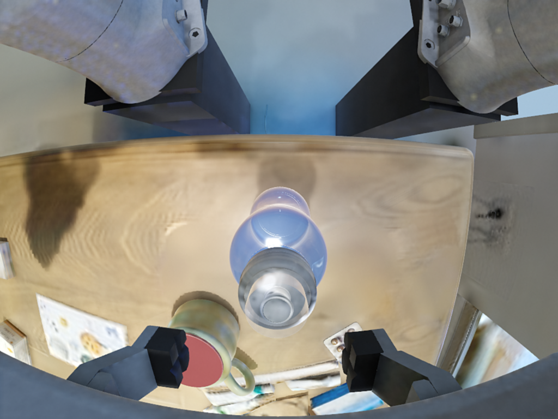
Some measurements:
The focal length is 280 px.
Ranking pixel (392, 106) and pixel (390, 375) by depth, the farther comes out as pixel (392, 106).
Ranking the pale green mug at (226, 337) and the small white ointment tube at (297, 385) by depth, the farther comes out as the small white ointment tube.
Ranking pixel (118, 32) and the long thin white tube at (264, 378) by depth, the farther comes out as the long thin white tube at (264, 378).
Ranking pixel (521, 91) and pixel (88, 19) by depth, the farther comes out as pixel (521, 91).
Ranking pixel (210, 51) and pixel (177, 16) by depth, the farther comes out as pixel (210, 51).
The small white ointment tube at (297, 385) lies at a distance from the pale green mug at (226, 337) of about 16.2 centimeters.
